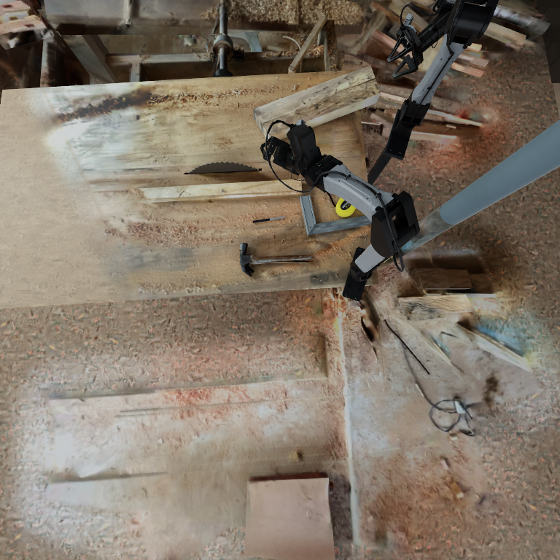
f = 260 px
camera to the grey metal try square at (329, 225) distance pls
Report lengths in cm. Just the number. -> 101.9
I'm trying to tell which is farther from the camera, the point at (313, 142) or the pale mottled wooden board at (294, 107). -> pale mottled wooden board at (294, 107)
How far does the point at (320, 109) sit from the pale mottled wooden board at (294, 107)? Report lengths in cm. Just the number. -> 10.3
